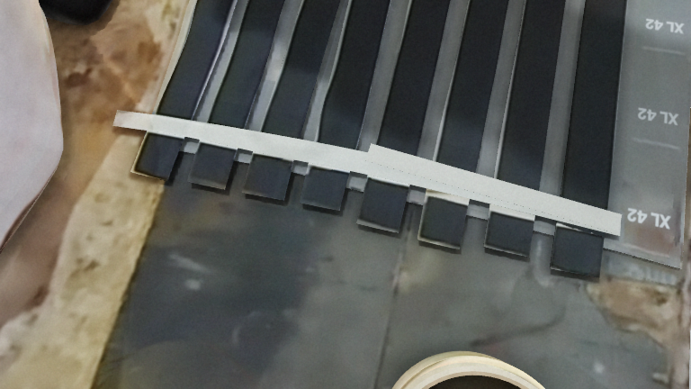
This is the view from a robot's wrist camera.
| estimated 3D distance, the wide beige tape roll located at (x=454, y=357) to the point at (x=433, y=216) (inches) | 3.0 |
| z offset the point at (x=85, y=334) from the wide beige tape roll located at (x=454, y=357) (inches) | 1.7 |
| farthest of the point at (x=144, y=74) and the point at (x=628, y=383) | point at (x=144, y=74) |
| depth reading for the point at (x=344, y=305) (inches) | 9.0 |
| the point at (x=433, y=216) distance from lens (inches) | 9.2 |
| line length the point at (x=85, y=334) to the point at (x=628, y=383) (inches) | 11.7 |
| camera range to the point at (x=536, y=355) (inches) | 8.4 |
